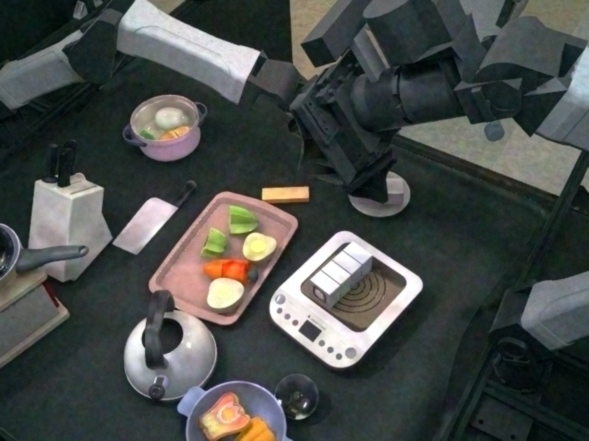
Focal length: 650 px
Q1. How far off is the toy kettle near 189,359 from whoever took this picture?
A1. approx. 82.2 centimeters

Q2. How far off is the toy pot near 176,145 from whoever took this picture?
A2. approx. 108.7 centimeters

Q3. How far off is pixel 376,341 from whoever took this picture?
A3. approx. 85.7 centimeters

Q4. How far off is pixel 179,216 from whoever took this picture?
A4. approx. 104.1 centimeters

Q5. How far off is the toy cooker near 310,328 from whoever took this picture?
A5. approx. 87.5 centimeters

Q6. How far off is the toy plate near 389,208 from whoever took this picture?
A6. approx. 102.8 centimeters

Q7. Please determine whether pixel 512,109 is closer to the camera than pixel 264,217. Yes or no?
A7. yes

